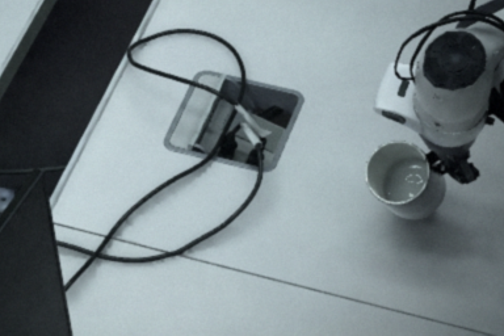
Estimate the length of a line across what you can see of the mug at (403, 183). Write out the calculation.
Real size ~ 8.8 cm
Opposite edges: (393, 212), (417, 147)
Size in the image = sqrt((417 - 393)**2 + (212 - 147)**2) = 69 px
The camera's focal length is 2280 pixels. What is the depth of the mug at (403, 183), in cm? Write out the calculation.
Distance = focal length * real size / size in the image = 2280 * 8.8 / 69 = 290.8 cm
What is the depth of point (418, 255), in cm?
290.8
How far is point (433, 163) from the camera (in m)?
2.839
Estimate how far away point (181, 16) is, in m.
3.245
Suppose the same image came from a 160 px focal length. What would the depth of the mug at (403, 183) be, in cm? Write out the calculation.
Distance = focal length * real size / size in the image = 160 * 8.8 / 69 = 20.4 cm
